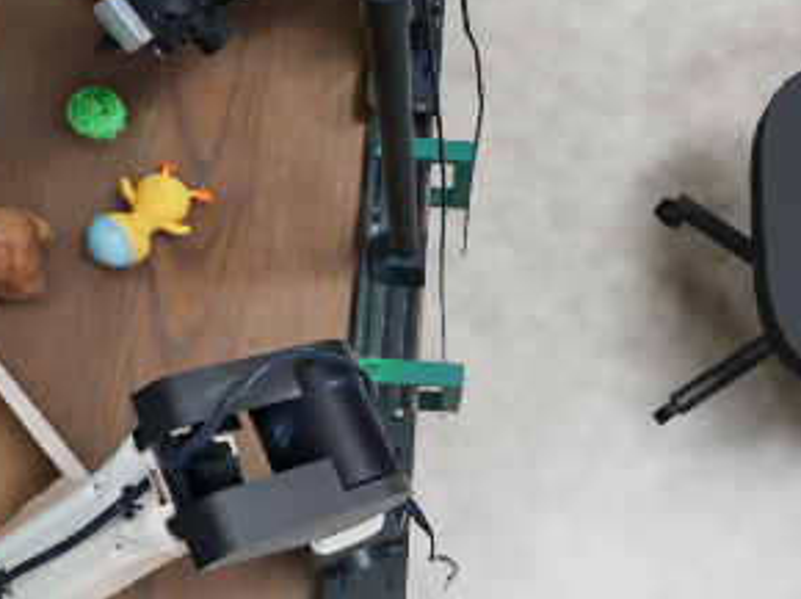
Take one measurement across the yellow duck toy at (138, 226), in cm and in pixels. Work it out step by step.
Real size ≈ 10.0 cm
Edge pixels: (109, 264), (176, 179)
Size in pixels = sqrt((176 - 109)^2 + (264 - 179)^2) = 108 px
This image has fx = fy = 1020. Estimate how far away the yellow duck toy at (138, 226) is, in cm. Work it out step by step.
Depth = focal length * real size / size in pixels = 1020 * 10.0 / 108 = 94.4 cm
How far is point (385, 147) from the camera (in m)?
0.73
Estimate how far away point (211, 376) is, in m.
0.48
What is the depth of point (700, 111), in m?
1.93
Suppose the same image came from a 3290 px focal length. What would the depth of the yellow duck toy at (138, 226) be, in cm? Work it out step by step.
Depth = focal length * real size / size in pixels = 3290 * 10.0 / 108 = 304.6 cm
